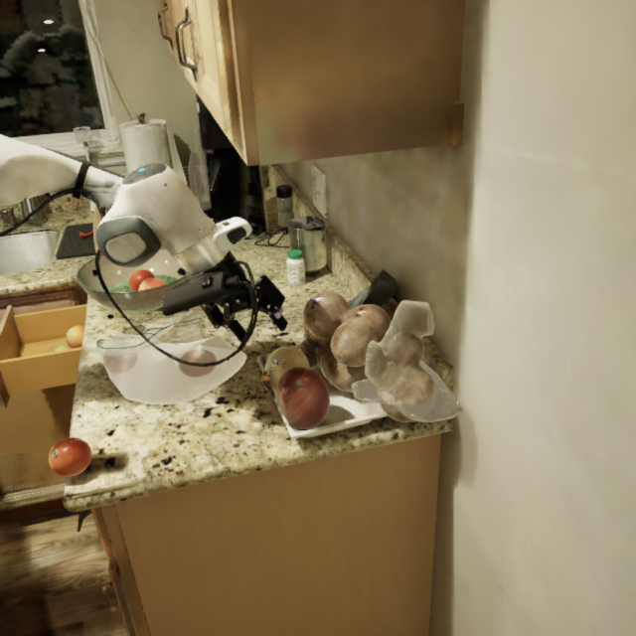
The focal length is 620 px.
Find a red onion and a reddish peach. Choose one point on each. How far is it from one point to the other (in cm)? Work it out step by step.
Red onion: at (297, 384), depth: about 101.5 cm
Reddish peach: at (78, 453), depth: about 97.8 cm
Offset across the image: about 36.1 cm
Depth offset = 101.5 - 97.8 = 3.7 cm
Straight-line distance = sqrt(offset across the image^2 + depth offset^2) = sqrt(36.1^2 + 3.7^2) = 36.3 cm
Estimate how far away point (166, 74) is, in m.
2.141
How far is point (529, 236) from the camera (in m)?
0.766
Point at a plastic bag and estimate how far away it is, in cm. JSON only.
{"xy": [385, 359], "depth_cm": 98.9}
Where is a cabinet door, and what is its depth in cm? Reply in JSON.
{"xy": [225, 108], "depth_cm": 82.9}
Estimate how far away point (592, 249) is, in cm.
65.5
